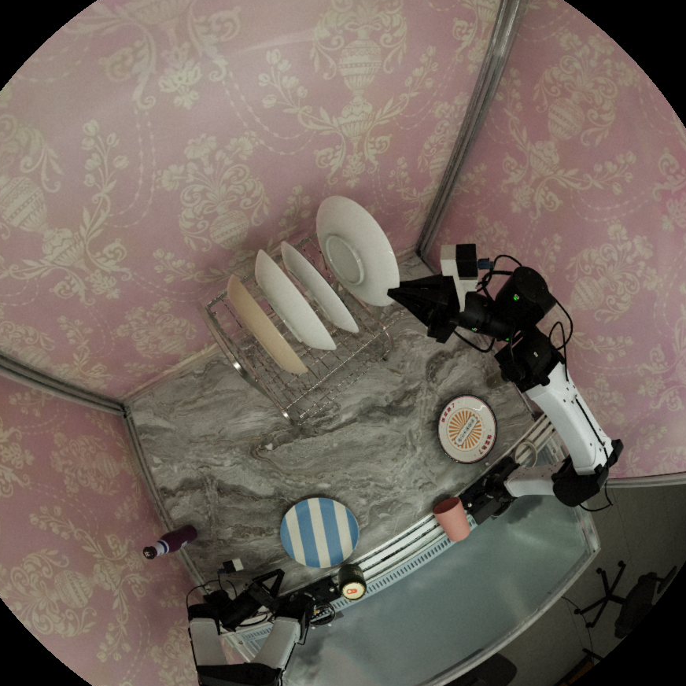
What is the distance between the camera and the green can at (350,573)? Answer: It's 53.9 cm away.
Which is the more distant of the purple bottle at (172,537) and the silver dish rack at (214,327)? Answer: Looks like the purple bottle.
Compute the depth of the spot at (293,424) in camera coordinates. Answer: About 62.3 cm from the camera.
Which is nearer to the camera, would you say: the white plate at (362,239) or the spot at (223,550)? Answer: Going with the white plate at (362,239).
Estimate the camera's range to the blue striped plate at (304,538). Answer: I'd estimate 61.7 cm.
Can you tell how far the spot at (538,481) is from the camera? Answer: 43.1 cm.
